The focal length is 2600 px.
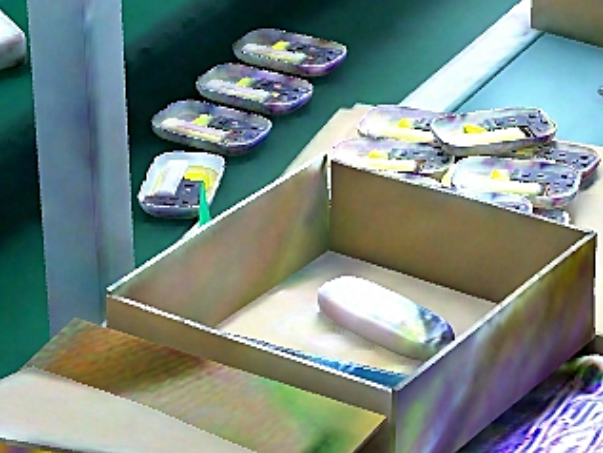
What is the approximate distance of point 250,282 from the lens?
1.536m

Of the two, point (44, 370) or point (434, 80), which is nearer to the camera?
point (44, 370)

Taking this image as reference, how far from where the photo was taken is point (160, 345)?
139.2cm

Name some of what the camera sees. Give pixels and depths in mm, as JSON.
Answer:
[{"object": "cardboard box", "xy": [303, 413], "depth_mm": 1339}]

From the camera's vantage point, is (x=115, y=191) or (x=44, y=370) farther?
(x=115, y=191)

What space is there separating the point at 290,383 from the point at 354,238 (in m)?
0.229

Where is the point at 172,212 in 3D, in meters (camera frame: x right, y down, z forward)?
(-0.088, -0.010, 1.783)

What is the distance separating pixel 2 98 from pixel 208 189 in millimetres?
229

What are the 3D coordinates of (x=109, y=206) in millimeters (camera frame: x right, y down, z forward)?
(-112, -12, 1520)

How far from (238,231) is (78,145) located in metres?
0.105

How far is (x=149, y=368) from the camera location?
4.526 ft

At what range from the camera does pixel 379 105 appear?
195.5 cm

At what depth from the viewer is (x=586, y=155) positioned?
182.2cm

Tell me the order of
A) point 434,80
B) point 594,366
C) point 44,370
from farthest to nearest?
point 434,80 → point 594,366 → point 44,370

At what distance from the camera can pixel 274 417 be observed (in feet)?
4.399

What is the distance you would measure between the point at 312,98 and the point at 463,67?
12.3cm

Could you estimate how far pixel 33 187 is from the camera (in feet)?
6.038

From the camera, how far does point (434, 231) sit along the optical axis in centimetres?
154.4
